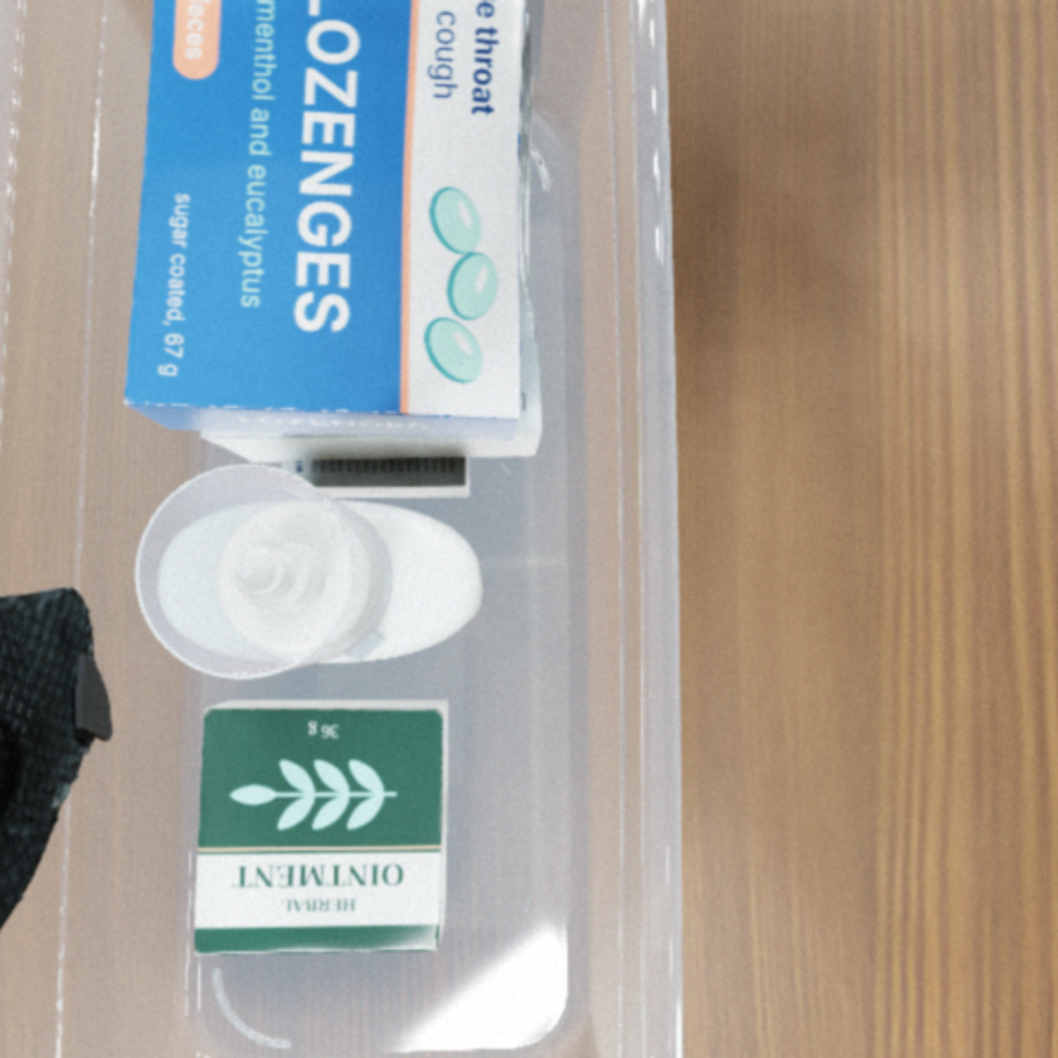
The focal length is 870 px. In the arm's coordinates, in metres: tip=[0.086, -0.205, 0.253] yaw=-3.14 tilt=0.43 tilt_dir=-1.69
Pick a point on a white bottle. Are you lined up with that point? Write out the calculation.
White bottle: pixel (432, 575)
Spot straight below the gripper: (531, 627)
Offset right in the image ≈ -0.022 m
Offset up in the image ≈ 0.011 m
Image right, in the arm's axes = (cos(yaw), sin(yaw)) = (cos(-3.14), sin(-3.14)) = (-1.000, -0.002)
Image up, in the arm's axes = (-sin(yaw), cos(yaw)) = (0.002, -1.000)
Move = offset right × image right + offset up × image up = -0.022 × (-1.000, -0.002) + 0.011 × (0.002, -1.000) = (0.022, -0.011) m
Target = tip + move = (0.086, -0.205) + (0.022, -0.011) = (0.108, -0.216) m
Length of the move = √(0.022² + (-0.011)²) = 0.025 m
Lined up (within 0.02 m)? 0.025 ≥ 0.02, so no
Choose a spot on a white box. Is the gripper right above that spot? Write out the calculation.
White box: pixel (406, 478)
Spot straight below the gripper: (531, 627)
Offset right in the image ≈ -0.036 m
Offset up in the image ≈ 0.041 m
Image right, in the arm's axes = (cos(yaw), sin(yaw)) = (cos(-3.14), sin(-3.14)) = (-1.000, -0.002)
Image up, in the arm's axes = (-sin(yaw), cos(yaw)) = (0.002, -1.000)
Move = offset right × image right + offset up × image up = -0.036 × (-1.000, -0.002) + 0.041 × (0.002, -1.000) = (0.036, -0.041) m
Target = tip + move = (0.086, -0.205) + (0.036, -0.041) = (0.122, -0.246) m
Length of the move = √(0.036² + (-0.041)²) = 0.055 m
Lined up (within 0.02 m)? 0.055 ≥ 0.02, so no
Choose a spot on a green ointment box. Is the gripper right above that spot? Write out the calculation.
Green ointment box: pixel (302, 829)
Spot straight below the gripper: (531, 627)
Offset right in the image ≈ -0.061 m
Offset up in the image ≈ -0.053 m
Image right, in the arm's axes = (cos(yaw), sin(yaw)) = (cos(-3.14), sin(-3.14)) = (-1.000, -0.002)
Image up, in the arm's axes = (-sin(yaw), cos(yaw)) = (0.002, -1.000)
Move = offset right × image right + offset up × image up = -0.061 × (-1.000, -0.002) + (-0.053) × (0.002, -1.000) = (0.061, 0.053) m
Target = tip + move = (0.086, -0.205) + (0.061, 0.053) = (0.147, -0.152) m
Length of the move = √(0.061² + 0.053²) = 0.081 m
Lined up (within 0.02 m)? 0.081 ≥ 0.02, so no
